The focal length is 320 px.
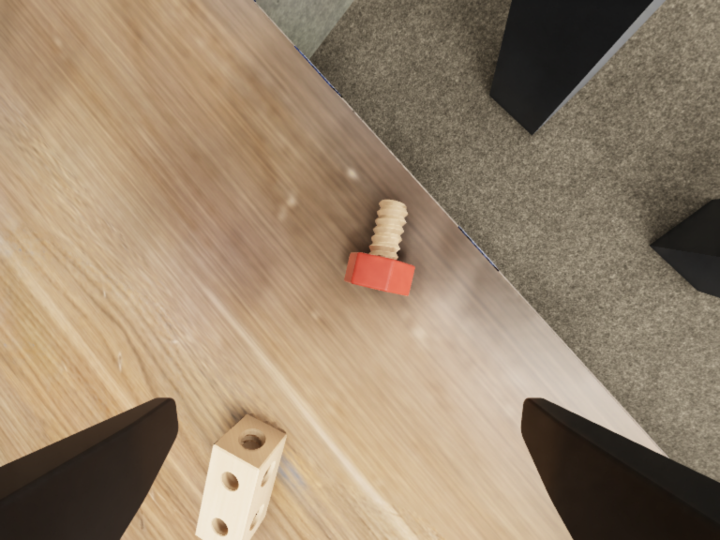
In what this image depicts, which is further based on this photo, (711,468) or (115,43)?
(711,468)

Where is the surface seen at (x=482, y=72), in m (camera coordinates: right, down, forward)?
(0.292, -0.471, 0.770)

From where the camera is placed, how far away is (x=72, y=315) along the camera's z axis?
0.210 meters

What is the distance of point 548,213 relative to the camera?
2.547 ft

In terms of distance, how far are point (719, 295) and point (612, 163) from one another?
0.337 m

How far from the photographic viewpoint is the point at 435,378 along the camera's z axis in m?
0.144

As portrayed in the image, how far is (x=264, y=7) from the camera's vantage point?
67.5 centimetres

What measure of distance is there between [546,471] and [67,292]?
0.268 metres

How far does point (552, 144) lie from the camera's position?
75.2 centimetres

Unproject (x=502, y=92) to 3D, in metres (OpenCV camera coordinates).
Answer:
(0.307, -0.384, 0.697)

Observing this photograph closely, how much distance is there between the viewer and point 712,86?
654 mm

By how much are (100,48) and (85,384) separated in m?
0.205

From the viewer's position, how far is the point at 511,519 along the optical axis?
5.67 inches

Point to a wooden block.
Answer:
[248,461]

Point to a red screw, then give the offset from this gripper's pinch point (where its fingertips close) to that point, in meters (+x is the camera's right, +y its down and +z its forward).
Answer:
[382, 262], offset (0.011, -0.040, 0.036)

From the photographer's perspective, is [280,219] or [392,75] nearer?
[280,219]

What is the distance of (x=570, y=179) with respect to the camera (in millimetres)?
752

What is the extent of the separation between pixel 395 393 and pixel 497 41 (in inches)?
35.20

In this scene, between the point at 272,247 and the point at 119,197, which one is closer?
the point at 272,247
